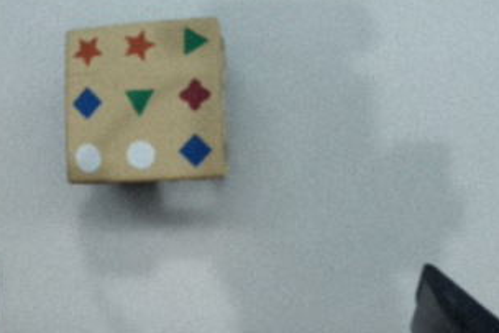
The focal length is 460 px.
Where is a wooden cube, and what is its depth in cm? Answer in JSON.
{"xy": [133, 120], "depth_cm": 15.5}
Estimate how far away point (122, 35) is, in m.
0.155
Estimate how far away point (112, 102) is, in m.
0.155
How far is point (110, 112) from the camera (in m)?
0.155
